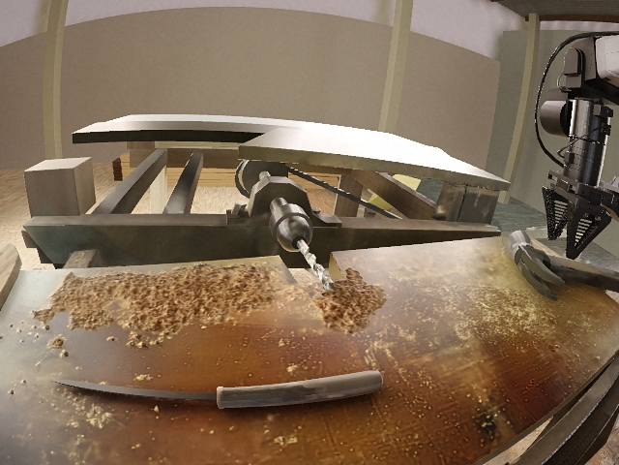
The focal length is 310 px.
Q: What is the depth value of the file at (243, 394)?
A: 18.3 cm.
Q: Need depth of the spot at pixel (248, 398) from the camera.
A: 18.2 cm.
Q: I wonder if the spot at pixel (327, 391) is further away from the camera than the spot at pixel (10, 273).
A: No.
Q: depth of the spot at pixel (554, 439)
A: 13.7 cm.
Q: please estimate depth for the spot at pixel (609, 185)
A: 25.8 cm.
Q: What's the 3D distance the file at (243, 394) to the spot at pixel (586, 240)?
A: 42.4 cm.
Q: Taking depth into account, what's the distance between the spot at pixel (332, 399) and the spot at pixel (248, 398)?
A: 5.9 cm.
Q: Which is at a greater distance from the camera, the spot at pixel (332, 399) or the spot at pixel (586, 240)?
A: The spot at pixel (586, 240).
